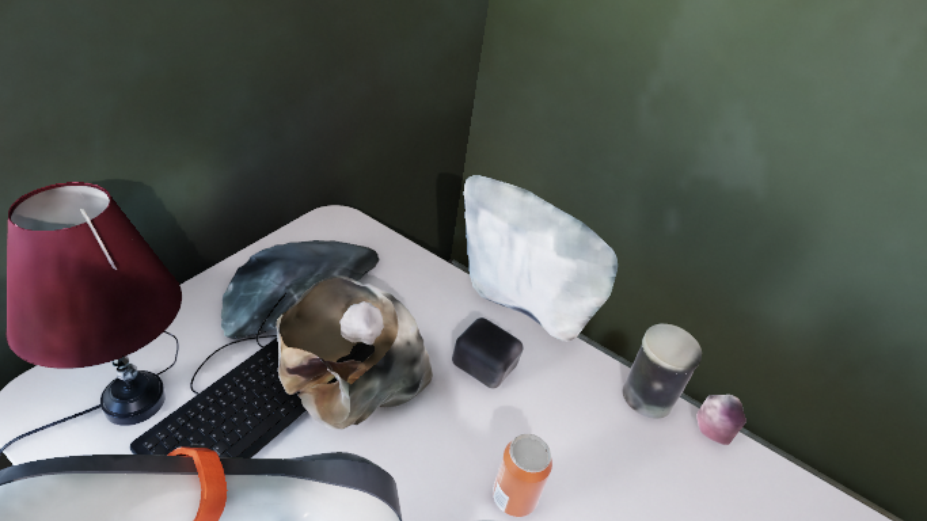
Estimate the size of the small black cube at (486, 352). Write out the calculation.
Actual size ≈ 10.5 cm
Edge pixels: (461, 335), (512, 369)
Size in the image = √((512 - 461)² + (369 - 335)²) = 61 px
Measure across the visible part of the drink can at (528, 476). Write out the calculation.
Actual size ≈ 6.4 cm
Edge pixels: (499, 467), (546, 482)
Size in the image = √((546 - 499)² + (482 - 467)²) = 49 px
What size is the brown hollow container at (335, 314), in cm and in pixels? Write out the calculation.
Actual size ≈ 22.2 cm
Edge pixels: (281, 379), (413, 317)
Size in the image = √((413 - 281)² + (379 - 317)²) = 146 px
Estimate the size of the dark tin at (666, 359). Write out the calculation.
Actual size ≈ 15.8 cm
Edge pixels: (640, 413), (682, 328)
Size in the image = √((682 - 640)² + (413 - 328)²) = 95 px
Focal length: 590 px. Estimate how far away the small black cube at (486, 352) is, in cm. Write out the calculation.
Depth = focal length × actual size / size in the image = 590 × 10.5 / 61 = 101.6 cm
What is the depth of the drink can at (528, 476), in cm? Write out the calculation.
Depth = focal length × actual size / size in the image = 590 × 6.4 / 49 = 77.1 cm
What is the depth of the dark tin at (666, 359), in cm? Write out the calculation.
Depth = focal length × actual size / size in the image = 590 × 15.8 / 95 = 98.1 cm
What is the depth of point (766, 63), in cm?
127.1
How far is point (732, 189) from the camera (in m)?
1.442
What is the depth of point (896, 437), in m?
1.478
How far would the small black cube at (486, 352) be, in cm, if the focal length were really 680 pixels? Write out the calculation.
Depth = focal length × actual size / size in the image = 680 × 10.5 / 61 = 117.0 cm
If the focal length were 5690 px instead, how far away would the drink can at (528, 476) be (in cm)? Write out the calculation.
Depth = focal length × actual size / size in the image = 5690 × 6.4 / 49 = 743.2 cm
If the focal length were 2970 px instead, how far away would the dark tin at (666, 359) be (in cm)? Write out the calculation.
Depth = focal length × actual size / size in the image = 2970 × 15.8 / 95 = 494.0 cm
